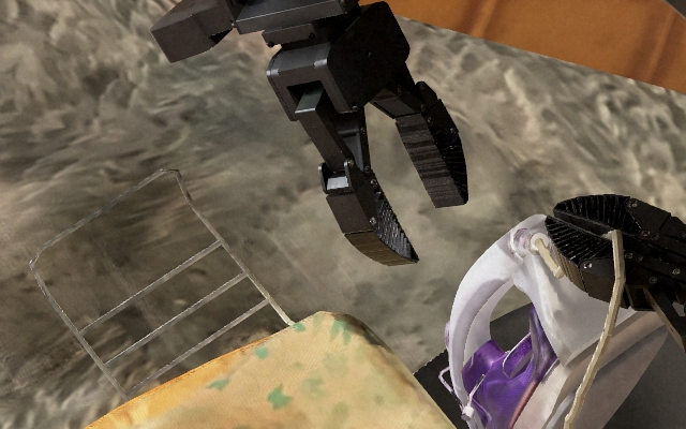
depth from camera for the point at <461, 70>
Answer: approx. 2.58 m
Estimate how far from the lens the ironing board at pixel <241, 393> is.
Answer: approx. 1.56 m
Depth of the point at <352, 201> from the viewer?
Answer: approx. 1.46 m
